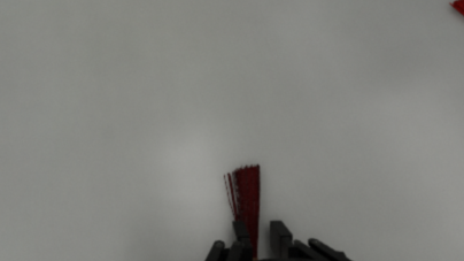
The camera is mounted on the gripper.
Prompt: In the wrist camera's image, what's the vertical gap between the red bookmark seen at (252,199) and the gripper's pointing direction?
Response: 0.016 m up

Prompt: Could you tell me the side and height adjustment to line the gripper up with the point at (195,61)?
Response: 0.038 m left; 0.121 m up

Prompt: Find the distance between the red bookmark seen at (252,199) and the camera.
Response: 0.202 m

